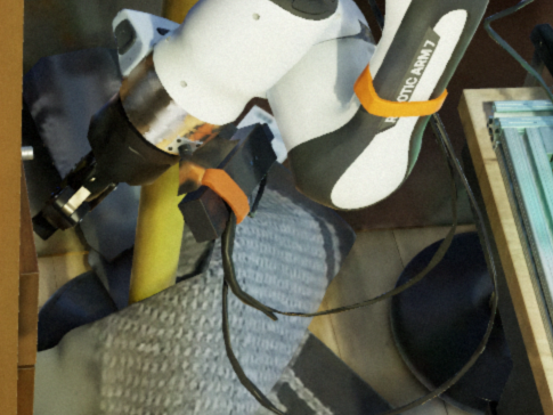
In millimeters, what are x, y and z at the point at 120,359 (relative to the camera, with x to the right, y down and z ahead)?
(-215, 210, 2421)

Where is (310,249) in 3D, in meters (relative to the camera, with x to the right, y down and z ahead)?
(0.050, 0.062, 2.611)

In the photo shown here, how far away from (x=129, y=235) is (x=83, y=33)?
546mm

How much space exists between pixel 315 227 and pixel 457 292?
0.25 m

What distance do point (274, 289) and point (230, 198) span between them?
1.08 metres

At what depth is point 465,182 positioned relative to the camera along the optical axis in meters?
1.35

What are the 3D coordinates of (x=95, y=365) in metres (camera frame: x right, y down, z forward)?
(-0.252, 0.220, 2.438)

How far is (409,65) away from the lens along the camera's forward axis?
4.181ft

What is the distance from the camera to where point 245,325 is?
2.41 meters

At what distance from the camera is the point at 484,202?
1832 millimetres

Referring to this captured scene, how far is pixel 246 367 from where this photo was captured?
2.42 m

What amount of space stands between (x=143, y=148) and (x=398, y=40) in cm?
24.7

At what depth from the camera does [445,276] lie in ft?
8.97

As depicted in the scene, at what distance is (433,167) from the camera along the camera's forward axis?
9.594ft

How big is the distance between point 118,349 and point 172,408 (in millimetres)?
116

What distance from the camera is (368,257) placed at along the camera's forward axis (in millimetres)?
2797

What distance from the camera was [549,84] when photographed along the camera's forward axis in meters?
3.08

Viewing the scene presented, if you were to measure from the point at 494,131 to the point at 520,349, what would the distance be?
22.8cm
